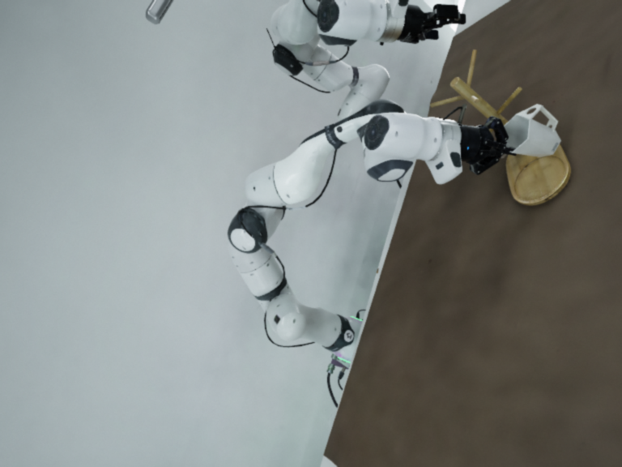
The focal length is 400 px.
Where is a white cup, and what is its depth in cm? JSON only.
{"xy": [530, 130], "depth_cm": 84.8}
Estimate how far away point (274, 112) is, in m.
1.852
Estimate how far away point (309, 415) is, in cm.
179.3
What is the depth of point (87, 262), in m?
1.421
